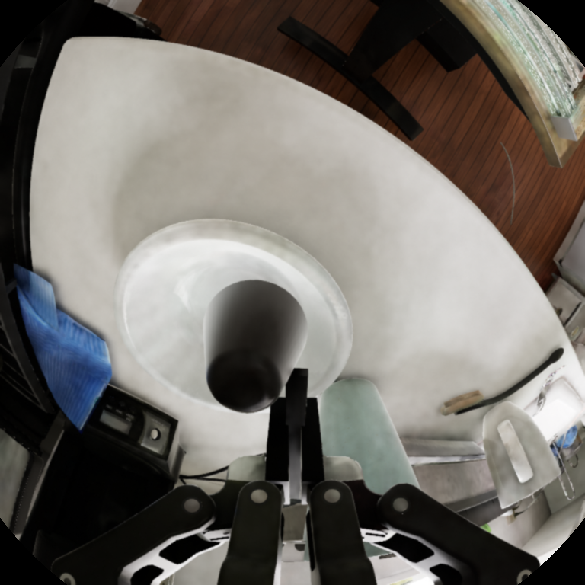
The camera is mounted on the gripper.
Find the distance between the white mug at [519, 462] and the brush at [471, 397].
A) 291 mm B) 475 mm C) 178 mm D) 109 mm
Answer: D)
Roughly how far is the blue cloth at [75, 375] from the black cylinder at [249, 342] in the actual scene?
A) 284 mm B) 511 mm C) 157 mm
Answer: A)
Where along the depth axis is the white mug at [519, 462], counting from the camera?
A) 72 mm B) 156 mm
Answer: B)
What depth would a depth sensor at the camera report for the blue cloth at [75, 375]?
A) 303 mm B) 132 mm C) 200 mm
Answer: C)
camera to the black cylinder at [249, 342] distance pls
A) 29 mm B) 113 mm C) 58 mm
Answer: C)
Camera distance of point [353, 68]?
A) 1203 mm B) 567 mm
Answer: B)
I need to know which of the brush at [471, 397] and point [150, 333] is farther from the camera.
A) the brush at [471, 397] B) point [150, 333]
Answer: A)
